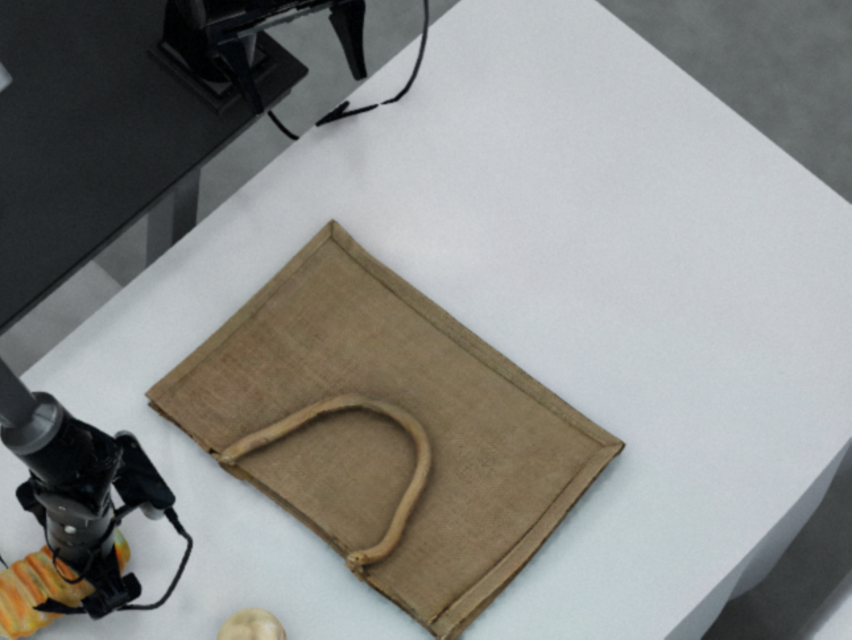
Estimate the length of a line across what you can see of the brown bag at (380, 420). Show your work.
Real size ~ 39.3 cm
Edge pixels: (241, 307), (539, 550)
Size in the image = sqrt((539 - 241)**2 + (550 - 307)**2) = 385 px
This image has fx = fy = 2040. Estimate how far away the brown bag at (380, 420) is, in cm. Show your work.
Depth = focal length * real size / size in the image = 2040 * 39.3 / 385 = 208.2 cm
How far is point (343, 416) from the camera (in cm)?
206.3
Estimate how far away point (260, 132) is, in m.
3.101
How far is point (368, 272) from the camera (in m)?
2.152
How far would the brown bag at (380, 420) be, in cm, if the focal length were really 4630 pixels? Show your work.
Depth = focal length * real size / size in the image = 4630 * 39.3 / 385 = 472.6 cm
